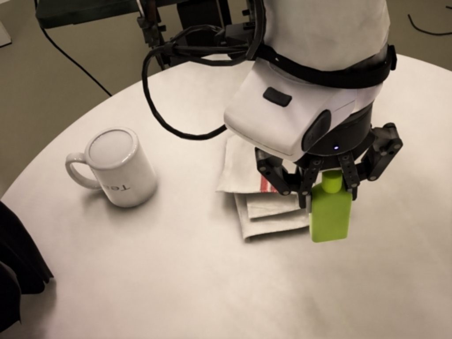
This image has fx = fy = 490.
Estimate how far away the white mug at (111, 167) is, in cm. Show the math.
True size ≈ 12.0 cm
Edges: (91, 139), (138, 204)
Apparent size = √((138 − 91)² + (204 − 139)²) = 80 px
Distance = focal length × true size ÷ apparent size = 490 × 12.0 ÷ 80 = 73.5 cm
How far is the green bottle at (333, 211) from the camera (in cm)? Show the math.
True size ≈ 4.2 cm
Edges: (311, 211), (350, 211)
Apparent size = 350 − 311 = 39 px
Distance = focal length × true size ÷ apparent size = 490 × 4.2 ÷ 39 = 52.8 cm
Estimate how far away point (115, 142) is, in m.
0.712
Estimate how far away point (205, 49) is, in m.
0.404
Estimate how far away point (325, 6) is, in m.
0.287
